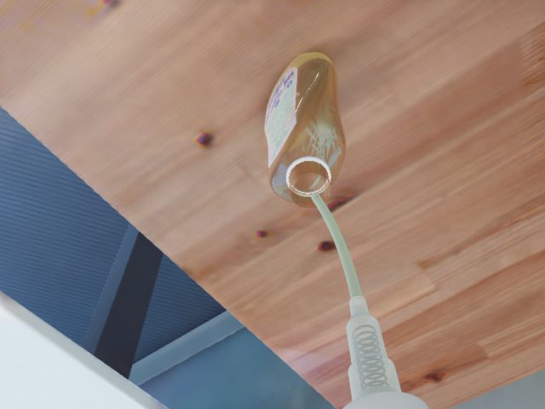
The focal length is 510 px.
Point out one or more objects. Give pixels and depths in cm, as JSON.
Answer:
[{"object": "clear bottle", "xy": [313, 92], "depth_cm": 31.3}]

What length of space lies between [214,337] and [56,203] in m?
0.58

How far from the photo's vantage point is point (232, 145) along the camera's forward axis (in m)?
0.42

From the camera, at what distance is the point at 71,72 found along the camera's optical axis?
383mm

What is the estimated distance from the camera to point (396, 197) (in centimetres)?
44.4

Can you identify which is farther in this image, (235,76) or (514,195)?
(514,195)

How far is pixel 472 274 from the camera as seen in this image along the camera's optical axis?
0.49 m

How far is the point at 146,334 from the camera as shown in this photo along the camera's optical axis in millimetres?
1587

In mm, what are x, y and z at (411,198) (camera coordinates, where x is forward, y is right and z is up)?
(445, 121, 5)

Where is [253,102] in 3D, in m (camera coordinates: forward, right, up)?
(0.396, -0.015, 0.079)

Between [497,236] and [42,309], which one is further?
[42,309]

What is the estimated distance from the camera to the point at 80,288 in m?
1.48

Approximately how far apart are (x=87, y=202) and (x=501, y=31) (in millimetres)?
1157

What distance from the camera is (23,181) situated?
4.220ft

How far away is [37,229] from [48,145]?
1058 mm

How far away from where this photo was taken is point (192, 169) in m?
0.43

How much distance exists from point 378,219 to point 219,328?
1.15 m

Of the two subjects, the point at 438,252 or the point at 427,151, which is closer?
the point at 427,151
